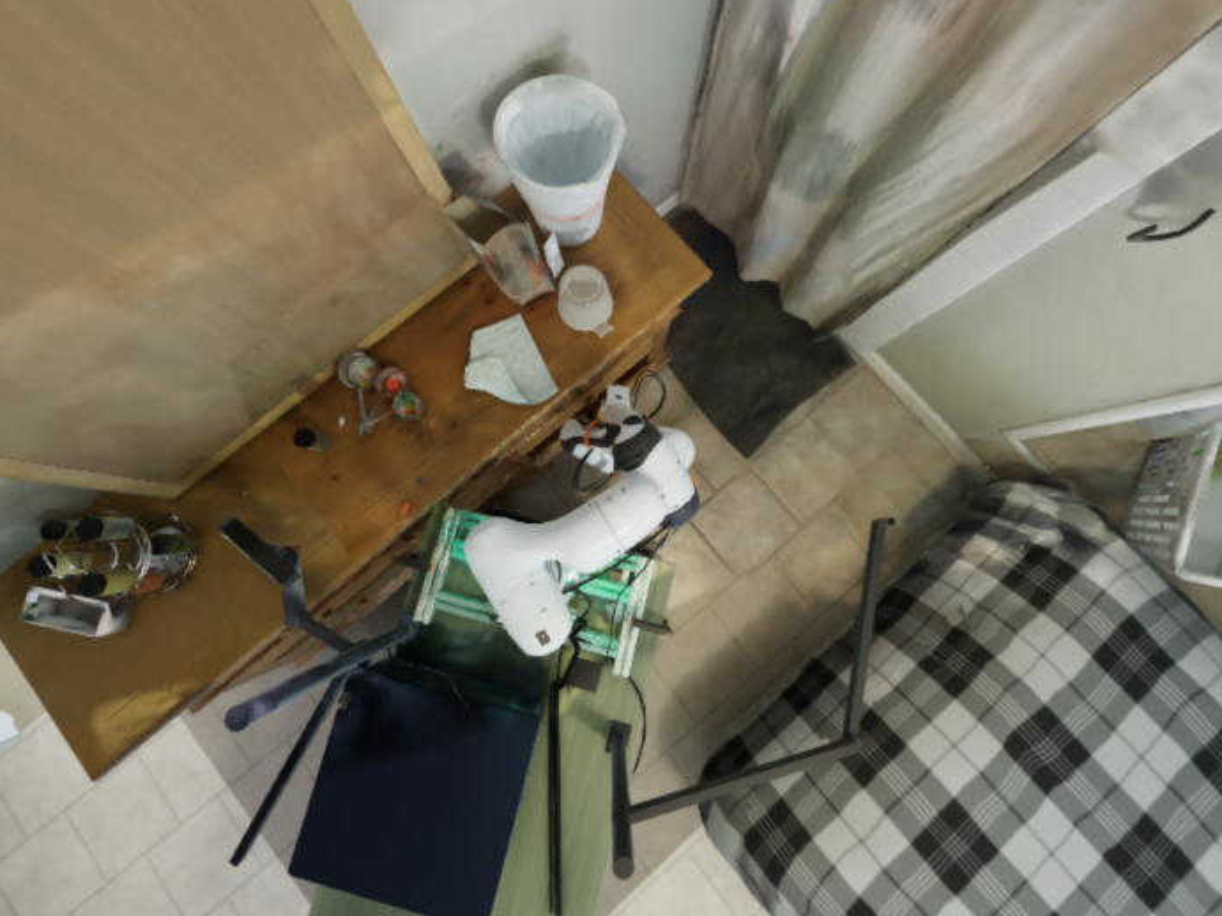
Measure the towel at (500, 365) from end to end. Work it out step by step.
Actual size ≈ 20.0 cm
Edge pixels: (482, 329), (519, 403)
Apparent size = √((519 - 482)² + (403 - 329)²) = 83 px
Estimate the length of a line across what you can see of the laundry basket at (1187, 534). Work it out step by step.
Actual size ≈ 44.6 cm
Edge pixels: (1208, 426), (1208, 585)
Apparent size = 585 - 426 = 159 px
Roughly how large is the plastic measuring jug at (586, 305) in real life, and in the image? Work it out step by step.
Actual size ≈ 15.5 cm
Edge pixels: (586, 265), (586, 330)
Apparent size = 330 - 265 = 65 px
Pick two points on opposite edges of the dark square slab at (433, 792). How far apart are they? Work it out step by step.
Actual size ≈ 40.0 cm
Edge pixels: (322, 761), (515, 816)
Apparent size = √((515 - 322)² + (816 - 761)²) = 201 px
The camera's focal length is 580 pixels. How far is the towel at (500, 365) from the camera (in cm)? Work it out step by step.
Depth = focal length × actual size / apparent size = 580 × 20.0 / 83 = 139.8 cm
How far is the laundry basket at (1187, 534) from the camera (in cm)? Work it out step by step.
Depth = focal length × actual size / apparent size = 580 × 44.6 / 159 = 162.7 cm
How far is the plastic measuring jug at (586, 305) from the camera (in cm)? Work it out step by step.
Depth = focal length × actual size / apparent size = 580 × 15.5 / 65 = 138.3 cm
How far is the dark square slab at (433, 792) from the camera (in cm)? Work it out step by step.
Depth = focal length × actual size / apparent size = 580 × 40.0 / 201 = 115.4 cm
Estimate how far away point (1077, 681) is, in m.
1.39
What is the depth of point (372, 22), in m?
0.88
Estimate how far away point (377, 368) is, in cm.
134.3
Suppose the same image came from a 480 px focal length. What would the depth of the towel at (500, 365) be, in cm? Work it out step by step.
Depth = focal length × actual size / apparent size = 480 × 20.0 / 83 = 115.7 cm
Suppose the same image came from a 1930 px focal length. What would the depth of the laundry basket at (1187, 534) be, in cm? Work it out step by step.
Depth = focal length × actual size / apparent size = 1930 × 44.6 / 159 = 541.4 cm
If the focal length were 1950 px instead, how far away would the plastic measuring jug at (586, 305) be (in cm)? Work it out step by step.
Depth = focal length × actual size / apparent size = 1950 × 15.5 / 65 = 465.0 cm
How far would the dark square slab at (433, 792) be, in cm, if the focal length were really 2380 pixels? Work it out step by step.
Depth = focal length × actual size / apparent size = 2380 × 40.0 / 201 = 473.6 cm
